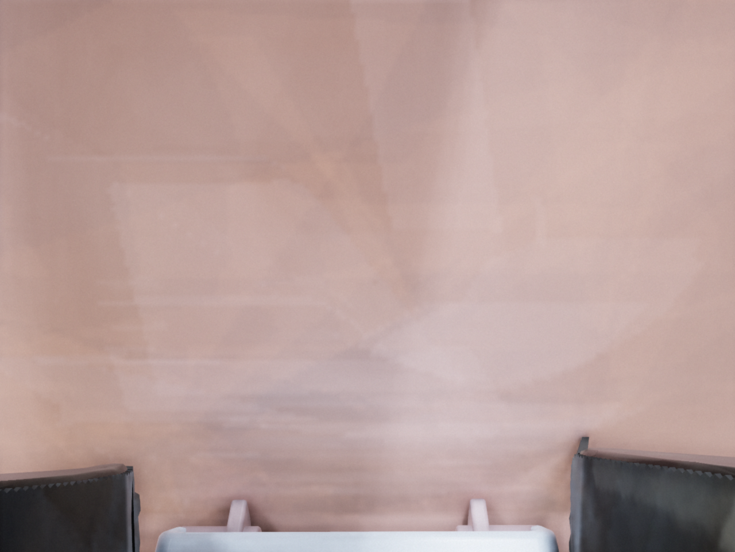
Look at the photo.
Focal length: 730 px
### The spot at x=85, y=324 — depth?
About 74 mm.

### Has the spot at x=70, y=534 got more than 100 mm of space between it and the camera? Write 1 for yes and 0 for no.
0

### Compute the depth of the spot at x=110, y=352 in camera coordinates.
About 77 mm.

### what depth is the spot at x=494, y=365 at
About 77 mm.

### How far away does the spot at x=124, y=375 sit from the point where this was shot?
About 79 mm.

### For this image, determine the depth of the spot at x=195, y=449.
About 85 mm.

